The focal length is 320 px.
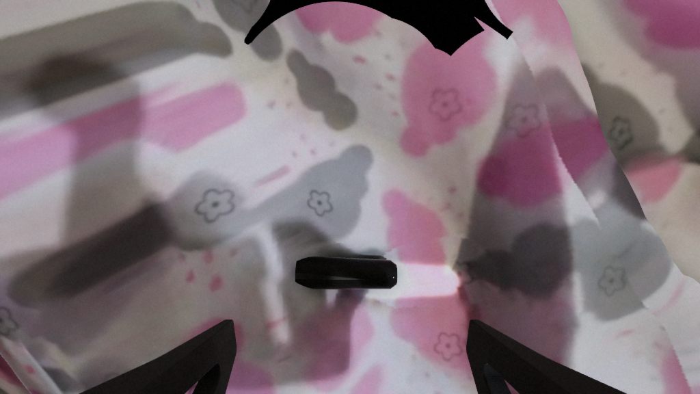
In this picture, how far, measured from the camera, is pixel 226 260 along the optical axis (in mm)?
150

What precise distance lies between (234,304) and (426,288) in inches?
3.75

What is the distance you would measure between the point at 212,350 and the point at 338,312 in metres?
0.078

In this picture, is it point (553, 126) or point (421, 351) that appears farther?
point (421, 351)

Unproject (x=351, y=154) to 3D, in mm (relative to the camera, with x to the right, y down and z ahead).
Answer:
(1, -23, 174)

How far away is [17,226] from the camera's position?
124mm

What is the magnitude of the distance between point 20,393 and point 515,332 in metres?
0.244

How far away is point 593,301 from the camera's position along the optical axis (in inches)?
5.91

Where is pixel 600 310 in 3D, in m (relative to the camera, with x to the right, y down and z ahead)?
(0.117, 0.053, 0.151)

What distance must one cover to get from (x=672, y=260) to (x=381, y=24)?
17.9 cm

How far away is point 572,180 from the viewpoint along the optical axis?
0.143m

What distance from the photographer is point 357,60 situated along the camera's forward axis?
0.150 m

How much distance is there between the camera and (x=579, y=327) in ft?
0.492

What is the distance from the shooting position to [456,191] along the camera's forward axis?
167 millimetres

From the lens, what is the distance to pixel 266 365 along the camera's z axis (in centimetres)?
15.0

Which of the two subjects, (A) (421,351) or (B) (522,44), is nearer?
(B) (522,44)
